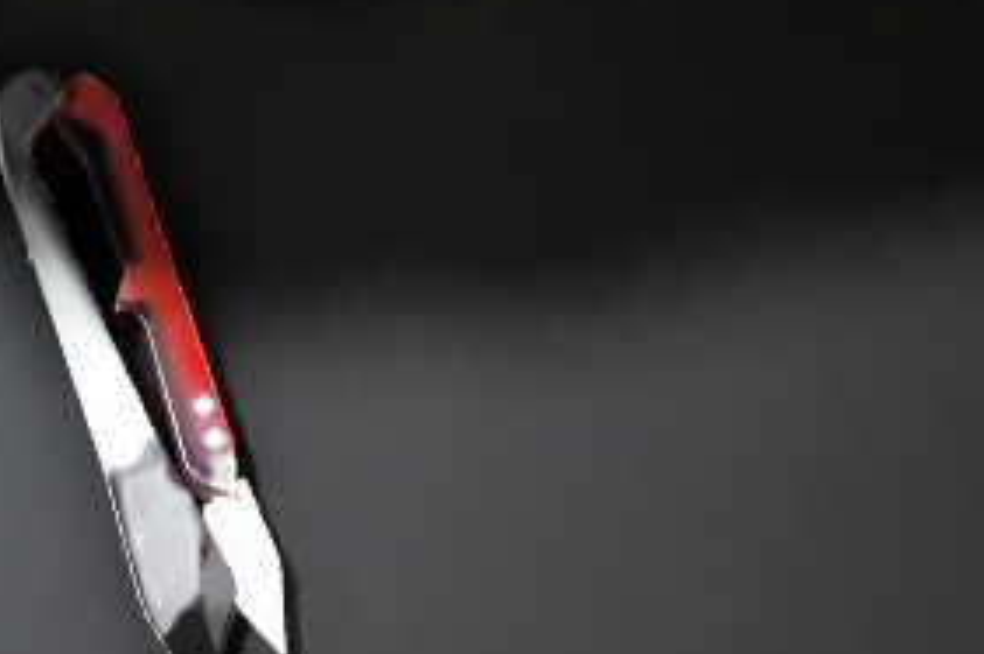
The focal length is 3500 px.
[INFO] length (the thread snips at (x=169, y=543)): 9.5 cm
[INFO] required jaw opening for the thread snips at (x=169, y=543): 2.0 cm
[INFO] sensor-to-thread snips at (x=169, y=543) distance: 50.8 cm
